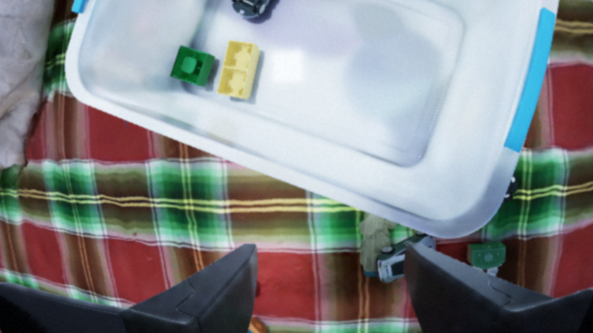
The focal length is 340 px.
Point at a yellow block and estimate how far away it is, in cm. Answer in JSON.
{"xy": [243, 78], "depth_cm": 26.6}
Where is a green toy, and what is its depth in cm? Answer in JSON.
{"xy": [476, 257], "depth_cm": 25.8}
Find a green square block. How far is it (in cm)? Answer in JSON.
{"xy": [190, 62], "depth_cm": 25.8}
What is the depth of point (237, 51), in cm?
27.1
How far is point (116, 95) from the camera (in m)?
0.178
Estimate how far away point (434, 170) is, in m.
0.223
